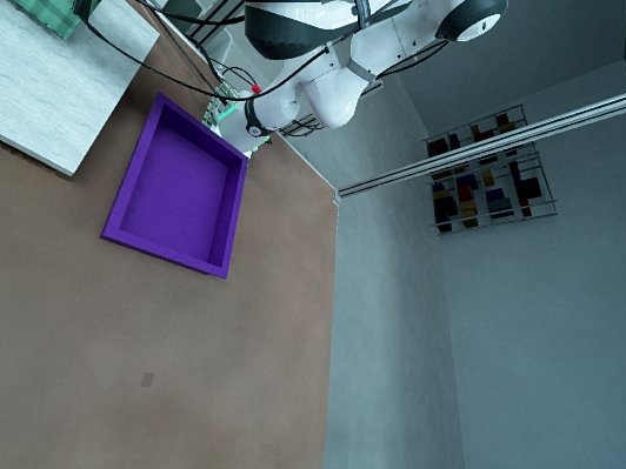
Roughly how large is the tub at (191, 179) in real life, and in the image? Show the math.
Real size ≈ 30.5 cm
Edge pixels: (128, 164), (239, 207)
Size in the image = sqrt((239 - 128)^2 + (207 - 164)^2) = 119 px
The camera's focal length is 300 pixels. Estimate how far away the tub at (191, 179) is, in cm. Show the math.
Distance from the camera = focal length * real size / size in the image = 300 * 30.5 / 119 = 76.9 cm
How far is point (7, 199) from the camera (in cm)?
53.3
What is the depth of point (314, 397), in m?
1.038
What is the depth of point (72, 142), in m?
0.558
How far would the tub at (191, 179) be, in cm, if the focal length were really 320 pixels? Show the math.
Distance from the camera = focal length * real size / size in the image = 320 * 30.5 / 119 = 82.0 cm
